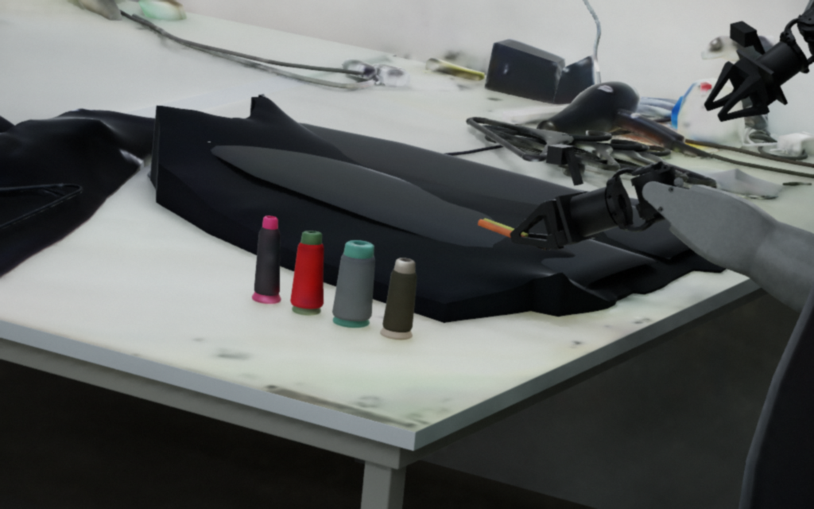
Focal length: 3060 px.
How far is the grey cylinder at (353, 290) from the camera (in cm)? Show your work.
Real size ≈ 11.9 cm
Edge pixels: (351, 328), (356, 240)
Size in pixels = sqrt((356 - 351)^2 + (328 - 240)^2) = 88 px
Distance from the camera = focal length * real size / size in pixels = 3060 * 11.9 / 88 = 413.8 cm
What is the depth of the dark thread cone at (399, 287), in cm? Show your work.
Real size ≈ 11.0 cm
Edge pixels: (395, 339), (402, 257)
Size in pixels = sqrt((402 - 395)^2 + (339 - 257)^2) = 82 px
Distance from the camera = focal length * real size / size in pixels = 3060 * 11.0 / 82 = 410.5 cm
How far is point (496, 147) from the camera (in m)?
5.263
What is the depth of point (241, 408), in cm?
389.0
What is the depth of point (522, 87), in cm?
570.4
